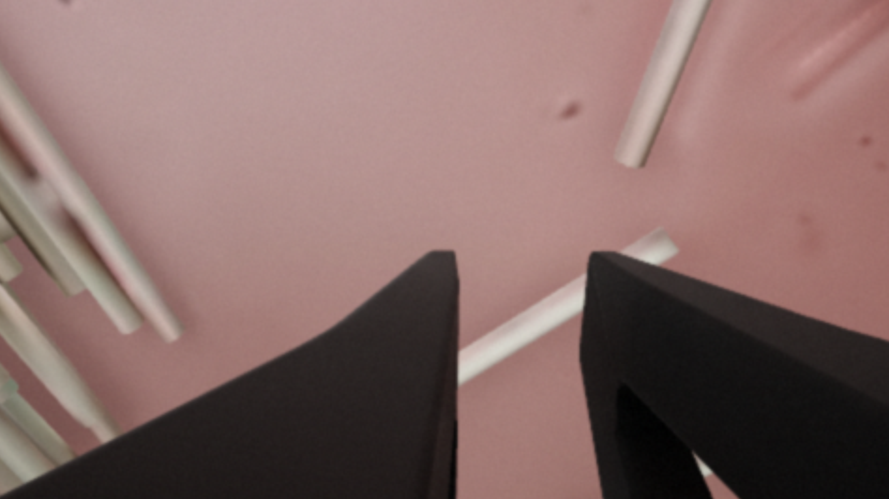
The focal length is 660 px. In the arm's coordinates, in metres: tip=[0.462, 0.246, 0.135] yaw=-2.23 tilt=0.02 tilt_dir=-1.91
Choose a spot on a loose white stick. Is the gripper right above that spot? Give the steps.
Loose white stick: at (542, 321)
Spot straight below the gripper: (484, 150)
Offset right in the image ~ 0.012 m
Offset up in the image ~ -0.034 m
Image right, in the arm's axes = (cos(yaw), sin(yaw)) = (cos(-2.23), sin(-2.23)) = (-0.612, -0.790)
Image up, in the arm's axes = (-sin(yaw), cos(yaw)) = (0.790, -0.612)
Move = offset right * image right + offset up * image up = 0.012 * (-0.612, -0.790) + (-0.034) * (0.790, -0.612) = (-0.034, 0.011) m
New position = tip + move = (0.462, 0.246) + (-0.034, 0.011) = (0.428, 0.257) m
Length of the move = sqrt((-0.034)**2 + 0.011**2) = 0.036 m
Lined up (within 0.02 m)? 0.036 >= 0.02, so no
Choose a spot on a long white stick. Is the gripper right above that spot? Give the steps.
Long white stick: at (691, 14)
Spot straight below the gripper: (484, 150)
Offset right in the image ~ 0.032 m
Offset up in the image ~ 0.025 m
Image right, in the arm's axes = (cos(yaw), sin(yaw)) = (cos(-2.23), sin(-2.23)) = (-0.612, -0.790)
Image up, in the arm's axes = (-sin(yaw), cos(yaw)) = (0.790, -0.612)
Move = offset right * image right + offset up * image up = 0.032 * (-0.612, -0.790) + 0.025 * (0.790, -0.612) = (0.000, -0.041) m
New position = tip + move = (0.462, 0.246) + (0.000, -0.041) = (0.462, 0.205) m
Length of the move = sqrt(0.000**2 + (-0.041)**2) = 0.041 m
Lined up (within 0.02 m)? 0.041 >= 0.02, so no
